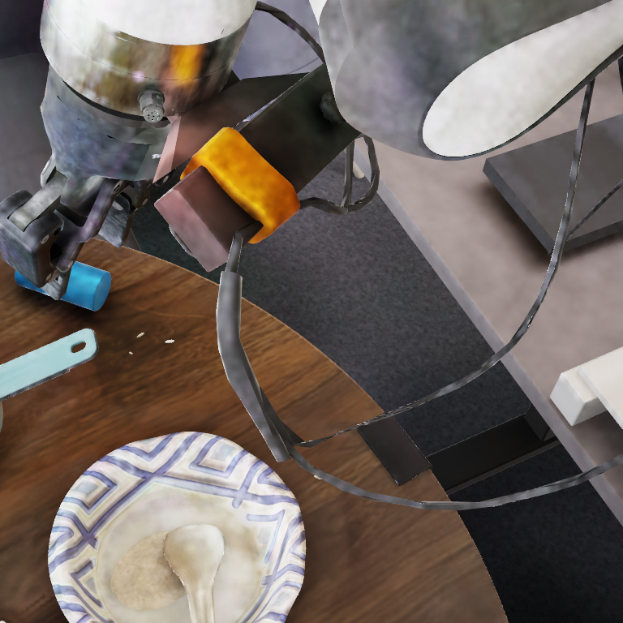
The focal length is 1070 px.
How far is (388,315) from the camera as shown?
2148mm

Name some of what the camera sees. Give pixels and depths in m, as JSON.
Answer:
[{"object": "small measuring cup", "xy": [22, 373], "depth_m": 0.642}, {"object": "cream spoon", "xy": [188, 547], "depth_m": 0.648}]

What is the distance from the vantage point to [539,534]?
6.199 feet

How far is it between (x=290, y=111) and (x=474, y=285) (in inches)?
26.11

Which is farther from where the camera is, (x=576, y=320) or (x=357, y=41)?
(x=576, y=320)

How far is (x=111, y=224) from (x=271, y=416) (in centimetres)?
21.6

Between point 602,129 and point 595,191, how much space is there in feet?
0.335

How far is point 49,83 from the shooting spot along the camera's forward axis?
503 mm

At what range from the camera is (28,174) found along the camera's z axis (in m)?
1.783

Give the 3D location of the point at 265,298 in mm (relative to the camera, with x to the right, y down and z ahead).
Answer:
(-91, -25, 2143)

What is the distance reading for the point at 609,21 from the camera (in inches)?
15.32

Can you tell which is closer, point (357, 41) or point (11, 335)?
point (357, 41)

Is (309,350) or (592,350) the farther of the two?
(592,350)

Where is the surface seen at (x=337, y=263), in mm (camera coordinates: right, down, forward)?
(53, -100, 2218)

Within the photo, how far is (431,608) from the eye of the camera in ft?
2.131

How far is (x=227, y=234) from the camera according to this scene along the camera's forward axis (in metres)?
0.460

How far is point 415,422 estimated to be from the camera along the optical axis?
2004 millimetres

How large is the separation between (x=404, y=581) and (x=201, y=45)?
1.192 ft
